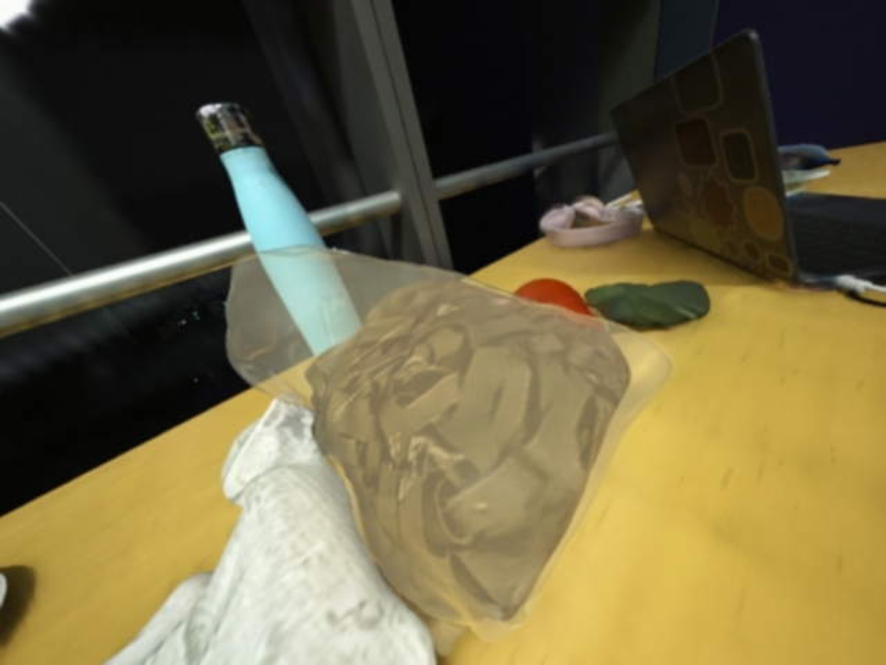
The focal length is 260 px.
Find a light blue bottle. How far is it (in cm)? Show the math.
Position in the image: (267, 225)
Edges: (242, 216), (292, 191)
Size in the image = √((292 - 242)² + (216 - 191)²) = 56 px
Physical size ≈ 5.1 cm
Depth = focal length × physical size / size in the image = 260 × 5.1 / 56 = 23.7 cm
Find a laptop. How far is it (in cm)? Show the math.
Position in the image: (712, 111)
Edges: (664, 77), (829, 290)
Size in the image = √((829 - 664)² + (290 - 77)²) = 269 px
Physical size ≈ 25.0 cm
Depth = focal length × physical size / size in the image = 260 × 25.0 / 269 = 24.2 cm
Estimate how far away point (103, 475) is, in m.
0.262
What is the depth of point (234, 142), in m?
0.222
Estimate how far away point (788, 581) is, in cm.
10.2
